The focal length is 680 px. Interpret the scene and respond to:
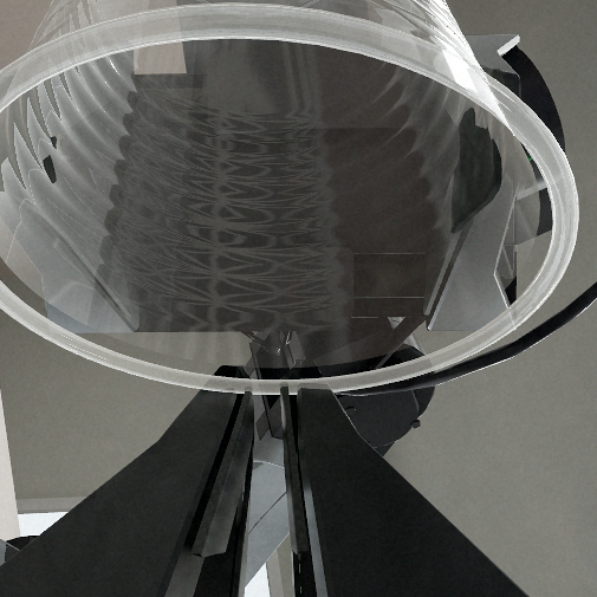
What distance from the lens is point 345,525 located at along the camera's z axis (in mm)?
70

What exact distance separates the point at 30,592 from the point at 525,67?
0.762ft

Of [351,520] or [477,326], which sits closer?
[351,520]

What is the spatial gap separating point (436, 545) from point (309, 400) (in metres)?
0.04

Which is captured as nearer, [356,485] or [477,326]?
[356,485]

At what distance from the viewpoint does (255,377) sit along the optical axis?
323 millimetres

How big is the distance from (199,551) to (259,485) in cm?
25.5

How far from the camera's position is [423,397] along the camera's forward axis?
29.1 centimetres

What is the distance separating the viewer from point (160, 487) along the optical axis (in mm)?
78

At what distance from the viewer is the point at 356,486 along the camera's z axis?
7.8 cm

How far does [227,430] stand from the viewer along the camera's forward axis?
0.10 metres

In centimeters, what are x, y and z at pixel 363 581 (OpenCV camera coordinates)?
(0.6, 2.5, 6.1)

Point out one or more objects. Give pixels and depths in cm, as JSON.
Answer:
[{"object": "clear plastic cup", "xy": [316, 156], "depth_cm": 12.6}]

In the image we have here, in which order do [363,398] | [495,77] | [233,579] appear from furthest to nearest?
[363,398]
[233,579]
[495,77]

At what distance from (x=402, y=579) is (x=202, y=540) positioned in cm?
2.0

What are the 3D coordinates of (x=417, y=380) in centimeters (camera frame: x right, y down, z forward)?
(4.0, 2.7, 22.7)

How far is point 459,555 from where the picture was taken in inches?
2.57

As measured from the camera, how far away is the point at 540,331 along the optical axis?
209 mm
